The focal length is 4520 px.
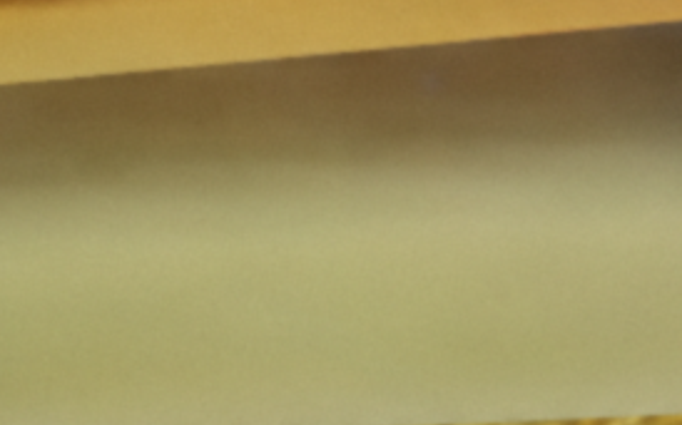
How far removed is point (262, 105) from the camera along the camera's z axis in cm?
92.2

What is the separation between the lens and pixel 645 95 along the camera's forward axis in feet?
2.883

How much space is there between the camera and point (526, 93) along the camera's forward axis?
0.891 m

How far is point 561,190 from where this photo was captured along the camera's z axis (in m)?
0.908

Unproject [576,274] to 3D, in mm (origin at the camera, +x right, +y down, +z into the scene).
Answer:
(48, 13, 926)

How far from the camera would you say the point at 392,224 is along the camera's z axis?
0.935 m

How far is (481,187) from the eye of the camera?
91.6 centimetres

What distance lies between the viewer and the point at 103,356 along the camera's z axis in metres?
1.004

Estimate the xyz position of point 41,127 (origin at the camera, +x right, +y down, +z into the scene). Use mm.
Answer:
(-63, -18, 953)

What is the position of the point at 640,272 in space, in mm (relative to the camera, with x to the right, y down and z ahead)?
(61, 12, 918)

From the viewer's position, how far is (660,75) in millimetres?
873

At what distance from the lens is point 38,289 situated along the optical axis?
99.4 centimetres
